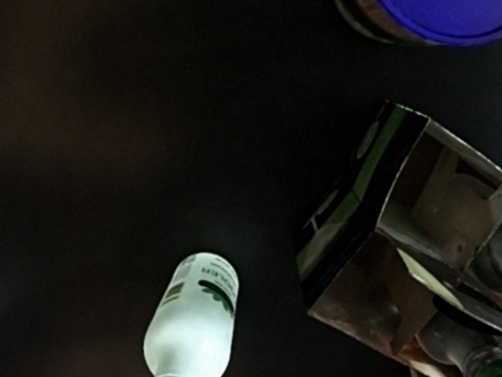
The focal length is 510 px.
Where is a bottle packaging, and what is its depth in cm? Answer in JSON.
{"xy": [367, 268], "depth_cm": 35.3}
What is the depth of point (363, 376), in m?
0.39
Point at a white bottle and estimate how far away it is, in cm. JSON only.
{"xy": [209, 287], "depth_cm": 30.0}
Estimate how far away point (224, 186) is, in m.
0.34
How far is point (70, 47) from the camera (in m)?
0.31
